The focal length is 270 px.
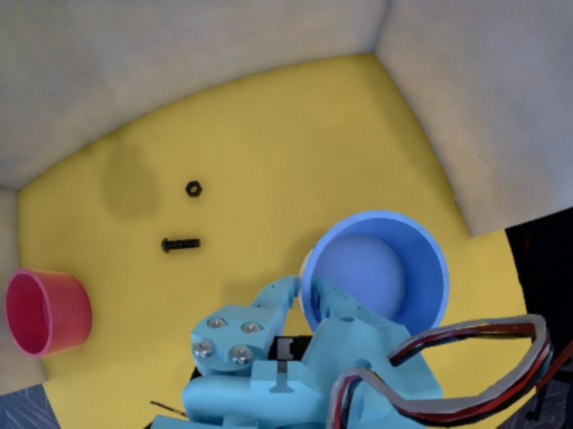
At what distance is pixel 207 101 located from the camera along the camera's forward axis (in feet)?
0.844

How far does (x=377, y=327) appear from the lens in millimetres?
80

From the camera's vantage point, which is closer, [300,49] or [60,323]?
[60,323]

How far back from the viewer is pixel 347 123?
25.3cm

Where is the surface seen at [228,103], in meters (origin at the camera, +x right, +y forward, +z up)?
(-0.058, 0.256, 0.112)

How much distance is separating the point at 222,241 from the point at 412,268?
15.0 centimetres

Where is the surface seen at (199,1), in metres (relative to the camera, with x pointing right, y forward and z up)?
(-0.066, 0.157, 0.163)

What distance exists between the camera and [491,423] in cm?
18.1

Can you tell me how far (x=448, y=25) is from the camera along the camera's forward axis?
152 mm

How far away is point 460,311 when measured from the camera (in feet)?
0.698

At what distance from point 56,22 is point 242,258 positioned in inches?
9.52

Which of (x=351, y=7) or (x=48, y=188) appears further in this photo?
(x=48, y=188)

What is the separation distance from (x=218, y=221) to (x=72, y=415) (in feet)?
0.942

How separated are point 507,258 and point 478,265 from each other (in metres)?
0.046

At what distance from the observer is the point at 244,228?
9.00 inches

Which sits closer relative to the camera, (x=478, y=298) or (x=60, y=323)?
(x=60, y=323)

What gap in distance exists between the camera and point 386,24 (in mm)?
224
